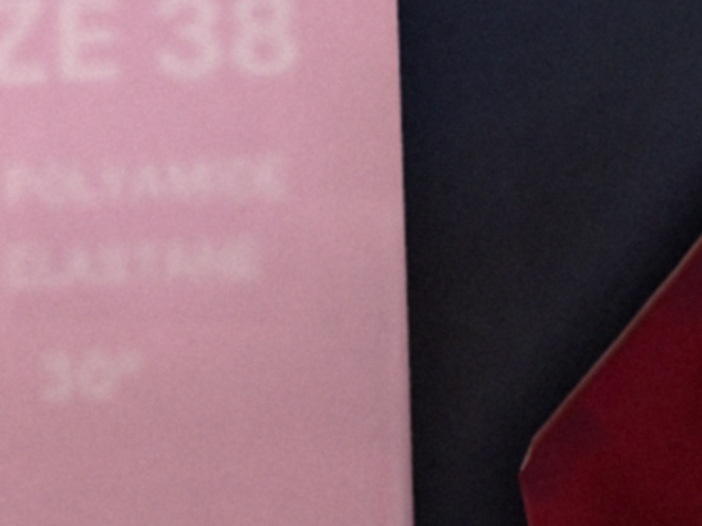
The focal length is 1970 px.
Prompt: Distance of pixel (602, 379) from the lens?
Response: 17.2 cm

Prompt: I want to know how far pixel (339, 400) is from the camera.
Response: 15.1 cm

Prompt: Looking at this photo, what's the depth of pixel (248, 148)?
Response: 15.0 cm

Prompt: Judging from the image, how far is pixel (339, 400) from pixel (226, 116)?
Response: 2.3 cm

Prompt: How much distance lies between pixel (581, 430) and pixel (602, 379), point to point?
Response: 0.5 cm

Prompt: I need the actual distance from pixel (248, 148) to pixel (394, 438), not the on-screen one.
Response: 2.5 cm

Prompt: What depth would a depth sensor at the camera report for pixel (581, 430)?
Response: 17.1 cm

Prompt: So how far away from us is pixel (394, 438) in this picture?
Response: 15.1 cm

